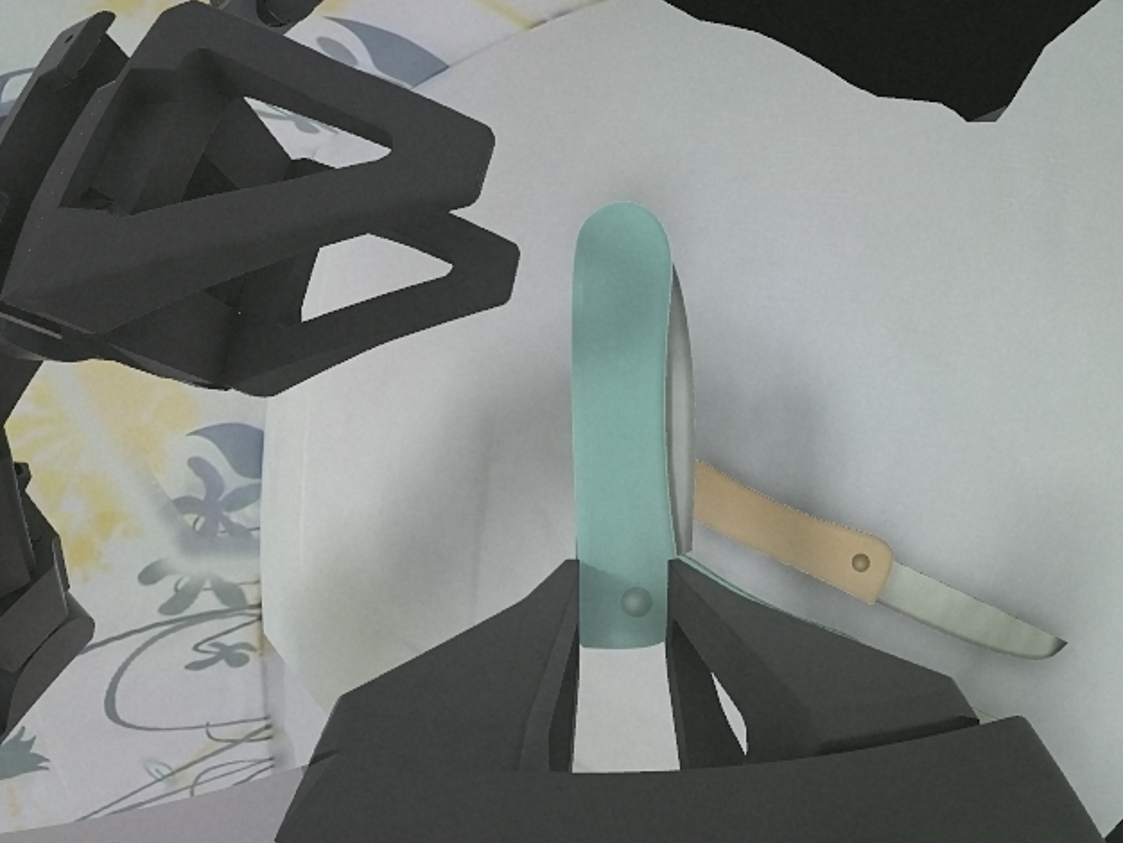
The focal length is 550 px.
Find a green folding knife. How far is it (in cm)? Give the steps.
Pixel: (618, 460)
Edge pixels: (572, 426), (694, 423)
Span in pixels = √((694 − 572)² + (426 − 423)²) = 122 px
Real span ≈ 2.6 cm
Depth = focal length × real span / span in pixels = 550 × 2.6 / 122 = 11.7 cm
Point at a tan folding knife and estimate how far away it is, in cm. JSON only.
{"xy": [966, 617], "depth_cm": 15.4}
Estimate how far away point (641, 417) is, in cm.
11.3
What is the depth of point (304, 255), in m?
0.122
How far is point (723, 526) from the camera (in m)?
0.209
